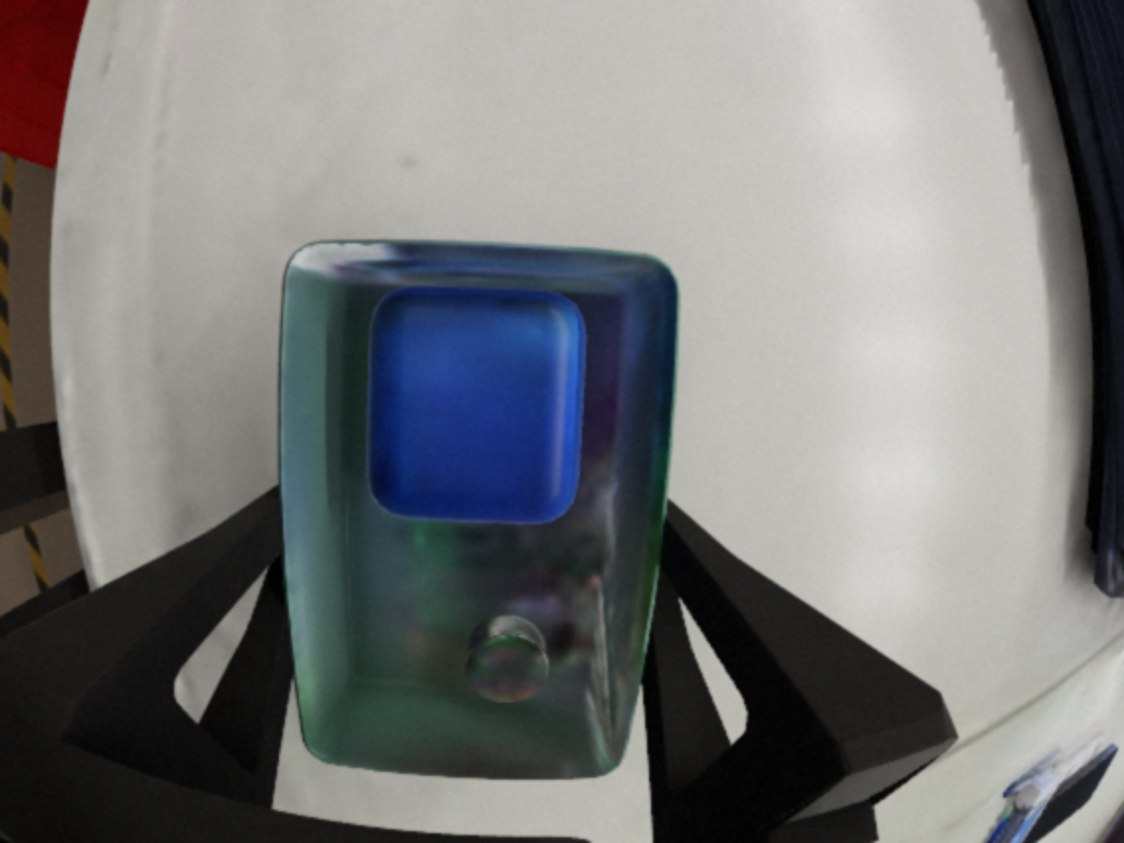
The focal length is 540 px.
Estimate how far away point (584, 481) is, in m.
0.123
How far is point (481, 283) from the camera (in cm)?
11.3
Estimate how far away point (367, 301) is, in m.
0.119
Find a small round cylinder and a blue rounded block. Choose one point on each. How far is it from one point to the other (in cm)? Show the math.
Small round cylinder: at (495, 659), depth ≈ 11.6 cm
Blue rounded block: at (499, 424), depth ≈ 9.6 cm
Gap across the image ≈ 5.4 cm
Depth gap = 11.6 − 9.6 = 2.0 cm
Straight-line distance = √(gap across the image² + depth gap²) = √(5.4² + 2.0²) = 5.8 cm
